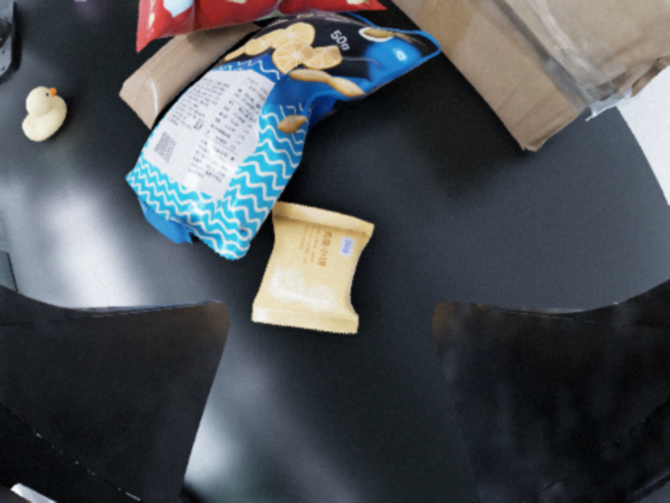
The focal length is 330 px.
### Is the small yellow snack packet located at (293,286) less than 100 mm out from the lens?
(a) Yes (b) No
(b)

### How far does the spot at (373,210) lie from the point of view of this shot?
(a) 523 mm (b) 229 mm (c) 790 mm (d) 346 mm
(b)

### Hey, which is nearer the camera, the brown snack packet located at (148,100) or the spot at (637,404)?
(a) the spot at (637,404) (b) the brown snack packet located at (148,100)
(a)

